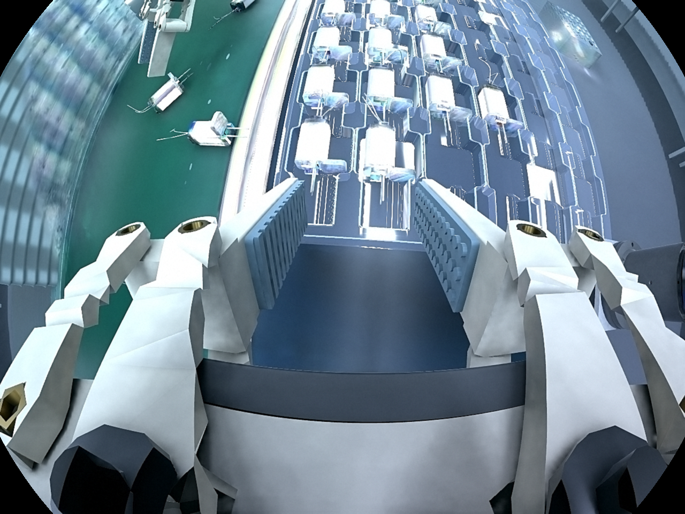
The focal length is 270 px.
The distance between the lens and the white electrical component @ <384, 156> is 19.6 centimeters.
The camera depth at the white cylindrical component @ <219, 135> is 21.1 centimeters.
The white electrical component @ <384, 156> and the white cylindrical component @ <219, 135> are 15.1 centimeters apart.
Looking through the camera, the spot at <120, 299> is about 22.8 centimeters away.
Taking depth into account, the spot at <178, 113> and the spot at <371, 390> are 35.6 centimeters apart.
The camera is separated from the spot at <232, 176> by 22.5 centimeters.
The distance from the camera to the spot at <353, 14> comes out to 22.0 centimeters.
